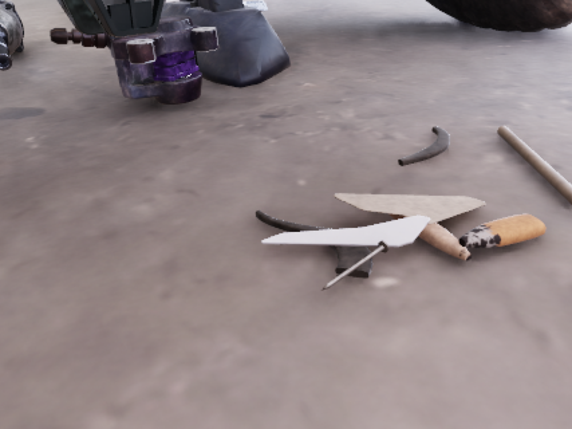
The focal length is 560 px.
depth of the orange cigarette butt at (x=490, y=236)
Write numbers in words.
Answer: one hundred seventy-six millimetres
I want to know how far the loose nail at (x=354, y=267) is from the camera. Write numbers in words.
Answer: one hundred seventy-one millimetres
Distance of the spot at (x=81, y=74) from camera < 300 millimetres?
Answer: no
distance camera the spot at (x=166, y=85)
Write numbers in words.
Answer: three hundred sixty-two millimetres
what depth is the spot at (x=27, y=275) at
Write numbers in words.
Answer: one hundred ninety-four millimetres
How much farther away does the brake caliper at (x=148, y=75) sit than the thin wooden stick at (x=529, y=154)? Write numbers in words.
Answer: one hundred thirty-seven millimetres
